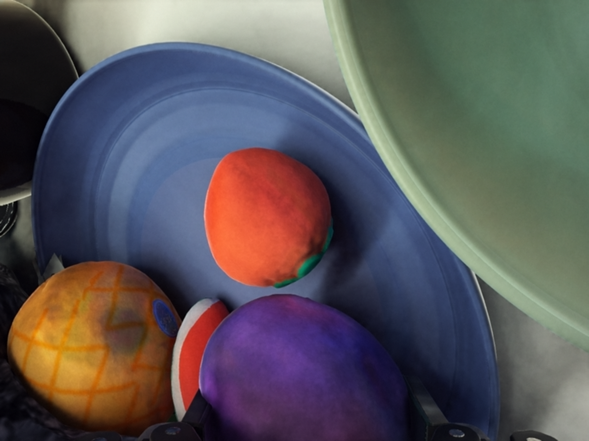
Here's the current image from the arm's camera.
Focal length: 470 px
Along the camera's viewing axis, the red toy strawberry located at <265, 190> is 6 inches out.
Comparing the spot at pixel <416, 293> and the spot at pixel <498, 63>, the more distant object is the spot at pixel <416, 293>.
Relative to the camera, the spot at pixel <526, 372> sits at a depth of 7 inches.
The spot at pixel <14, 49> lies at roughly 9 inches from the camera.
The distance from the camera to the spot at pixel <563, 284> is 3 inches.
